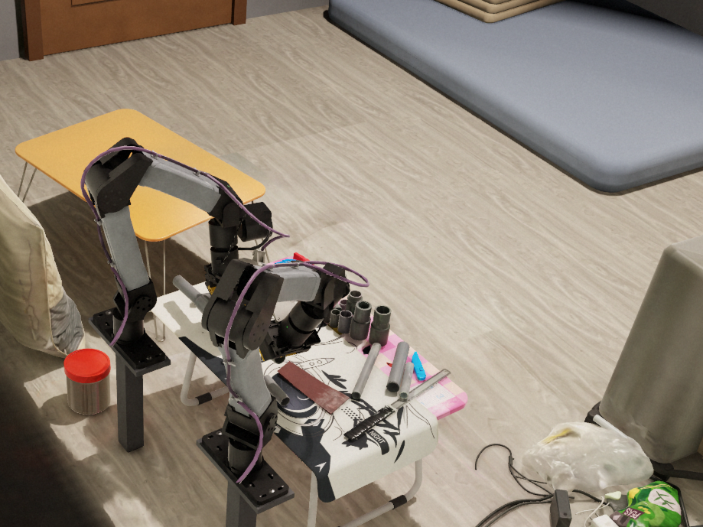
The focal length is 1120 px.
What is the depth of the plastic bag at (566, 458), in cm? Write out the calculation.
Actual size ≈ 28.6 cm
Endpoints: (521, 463), (642, 450)
Size in the image = √((642 − 521)² + (463 − 450)²) = 122 px
Distance = focal length × actual size / size in the image = 1120 × 28.6 / 122 = 262.6 cm
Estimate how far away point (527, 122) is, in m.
3.77
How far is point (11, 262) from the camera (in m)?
2.50
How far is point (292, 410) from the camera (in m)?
2.21
